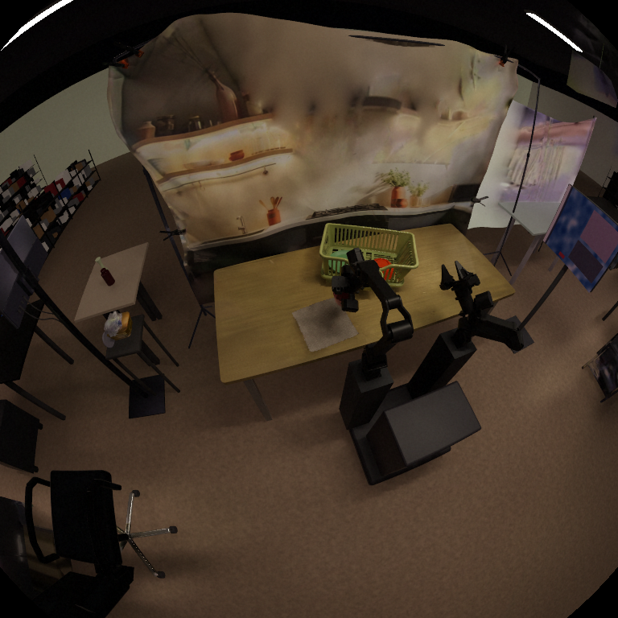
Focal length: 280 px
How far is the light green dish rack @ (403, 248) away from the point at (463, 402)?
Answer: about 0.81 metres
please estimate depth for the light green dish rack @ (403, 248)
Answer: about 1.34 metres
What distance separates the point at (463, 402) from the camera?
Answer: about 1.06 metres
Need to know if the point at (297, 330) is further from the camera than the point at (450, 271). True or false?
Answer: false
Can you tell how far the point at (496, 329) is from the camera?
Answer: about 0.95 metres
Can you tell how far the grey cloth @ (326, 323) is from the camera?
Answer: about 1.21 metres
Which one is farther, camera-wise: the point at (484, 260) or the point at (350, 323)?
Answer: the point at (484, 260)
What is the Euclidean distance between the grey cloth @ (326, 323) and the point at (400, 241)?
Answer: about 0.59 metres
